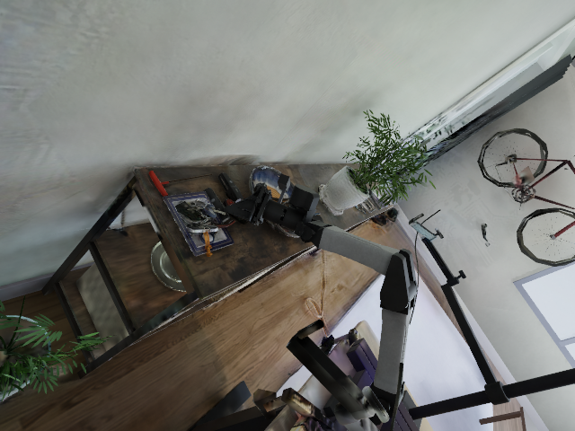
Operator: quick q: the potted plant at (30, 335) under 500 millimeters from the cam? True or false?
Robot: False.
Operator: What depth would a depth sensor at the camera report for the surface at (414, 5)? Report lengths in mm. Number only.
Robot: 855
Operator: I'm trying to figure out if the black torch at (219, 206) or the surface at (18, 53) is closer to the camera. Which?
Robot: surface at (18, 53)
Operator: Distance of the surface at (73, 415) from the lens? Report lengths in mm. Number only.
Robot: 1081
Operator: I wonder if the surface at (353, 313) is further away from the camera than the surface at (172, 207). True or false?
Robot: True.
